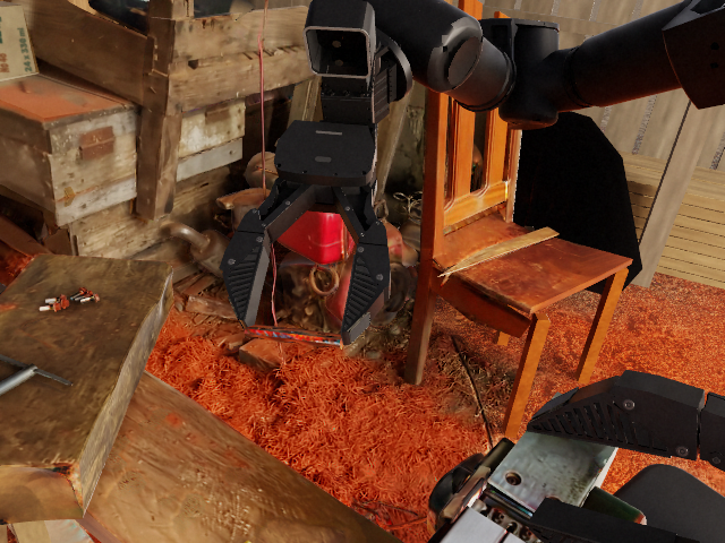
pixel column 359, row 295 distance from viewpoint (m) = 0.4
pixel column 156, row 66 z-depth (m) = 1.6
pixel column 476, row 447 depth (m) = 1.7
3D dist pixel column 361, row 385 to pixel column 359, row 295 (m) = 1.4
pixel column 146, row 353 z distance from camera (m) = 0.8
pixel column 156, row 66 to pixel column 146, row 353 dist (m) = 1.1
